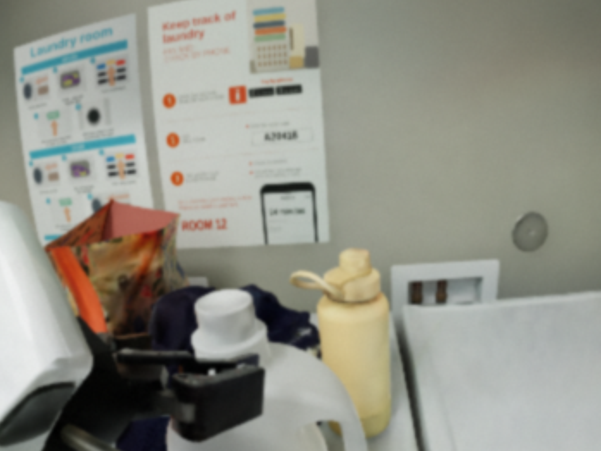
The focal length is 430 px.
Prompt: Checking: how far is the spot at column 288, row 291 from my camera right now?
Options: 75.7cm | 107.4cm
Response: 107.4cm

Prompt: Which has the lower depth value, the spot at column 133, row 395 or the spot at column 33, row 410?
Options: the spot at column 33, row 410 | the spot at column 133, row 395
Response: the spot at column 33, row 410

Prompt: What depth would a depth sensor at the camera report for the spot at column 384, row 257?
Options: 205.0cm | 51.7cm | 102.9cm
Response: 102.9cm

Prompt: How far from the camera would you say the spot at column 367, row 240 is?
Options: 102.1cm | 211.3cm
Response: 102.1cm

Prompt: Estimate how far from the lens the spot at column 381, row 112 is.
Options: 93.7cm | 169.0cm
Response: 93.7cm

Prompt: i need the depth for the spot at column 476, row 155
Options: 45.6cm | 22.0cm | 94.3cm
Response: 94.3cm

